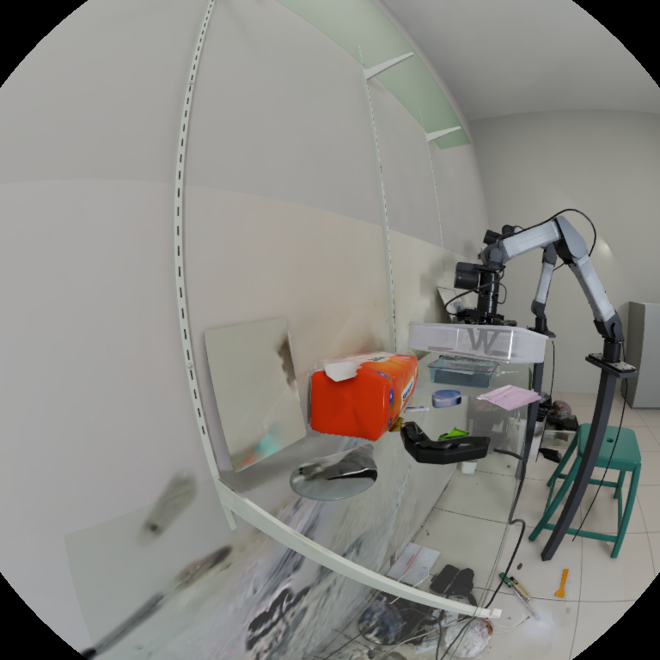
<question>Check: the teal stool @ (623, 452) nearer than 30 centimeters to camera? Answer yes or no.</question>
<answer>no</answer>
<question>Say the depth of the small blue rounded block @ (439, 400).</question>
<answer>about 50.4 centimeters</answer>
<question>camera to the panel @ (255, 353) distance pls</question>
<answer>about 40.3 centimeters</answer>
